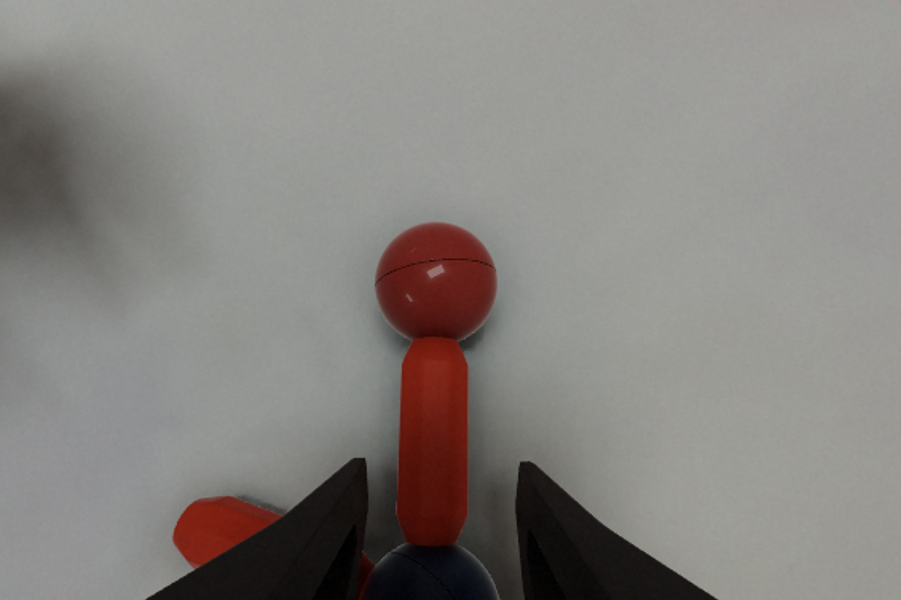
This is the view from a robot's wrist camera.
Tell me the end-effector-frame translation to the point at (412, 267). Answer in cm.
left by 0.8 centimeters, then up by 4.4 centimeters, then forward by 2.7 centimeters
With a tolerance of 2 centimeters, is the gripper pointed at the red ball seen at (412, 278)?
nope
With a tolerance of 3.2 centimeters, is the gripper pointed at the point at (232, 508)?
nope
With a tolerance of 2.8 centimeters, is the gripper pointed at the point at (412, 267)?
nope
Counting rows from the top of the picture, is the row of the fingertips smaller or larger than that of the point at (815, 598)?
smaller
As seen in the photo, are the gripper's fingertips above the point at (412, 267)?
nope
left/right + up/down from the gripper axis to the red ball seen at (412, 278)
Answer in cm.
left by 0.8 centimeters, then up by 4.1 centimeters
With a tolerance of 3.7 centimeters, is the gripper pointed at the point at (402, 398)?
yep
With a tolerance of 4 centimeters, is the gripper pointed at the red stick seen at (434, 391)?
yep
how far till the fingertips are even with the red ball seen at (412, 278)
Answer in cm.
2.6 centimeters
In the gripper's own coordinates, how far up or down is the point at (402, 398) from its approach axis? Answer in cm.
up by 1.2 centimeters
